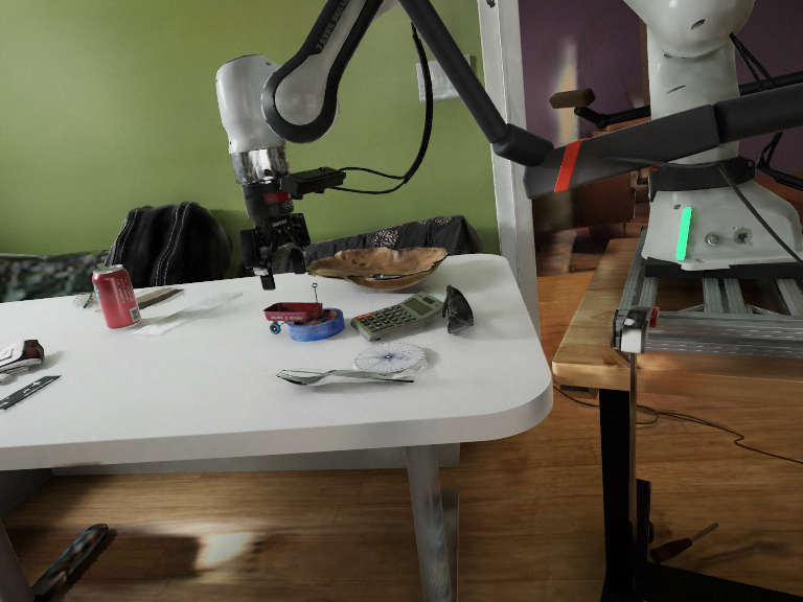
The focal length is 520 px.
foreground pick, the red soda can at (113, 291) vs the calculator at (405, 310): the calculator
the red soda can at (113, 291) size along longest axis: 12.8 cm
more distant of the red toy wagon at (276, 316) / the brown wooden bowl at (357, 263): the brown wooden bowl
